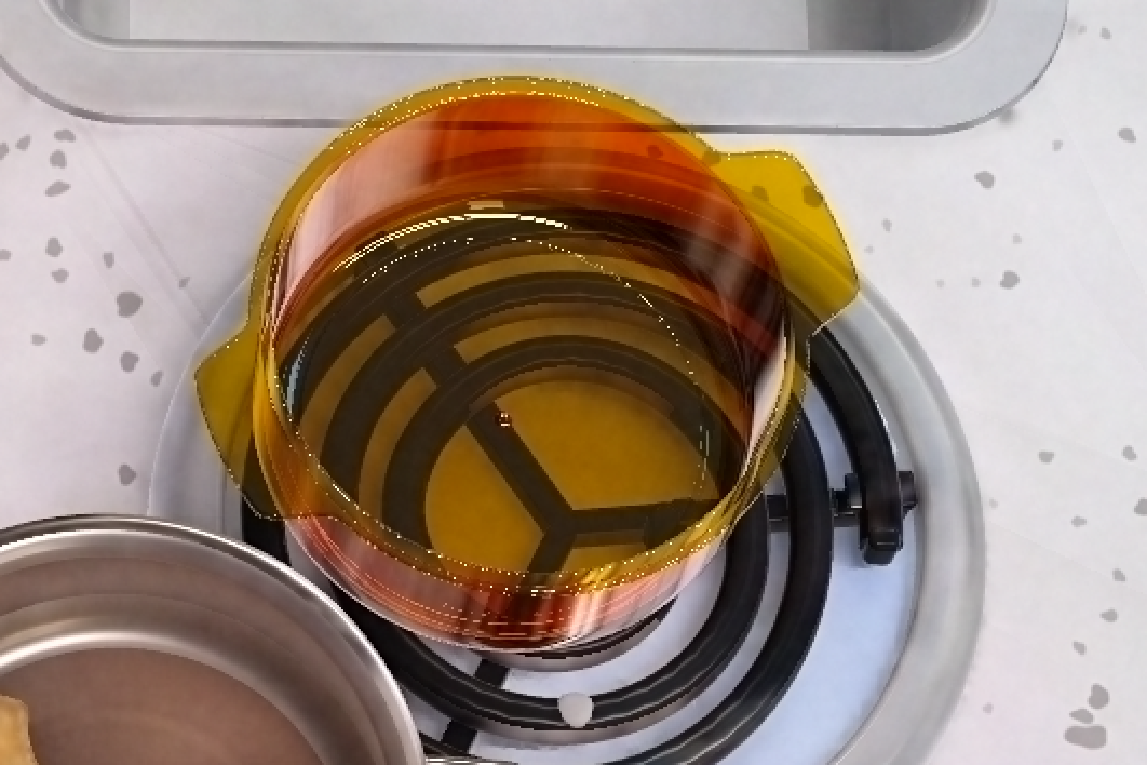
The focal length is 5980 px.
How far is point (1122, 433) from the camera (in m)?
0.971
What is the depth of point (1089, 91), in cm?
99.4
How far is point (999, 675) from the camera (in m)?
0.953
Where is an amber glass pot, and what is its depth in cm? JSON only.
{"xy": [541, 424], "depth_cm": 94.0}
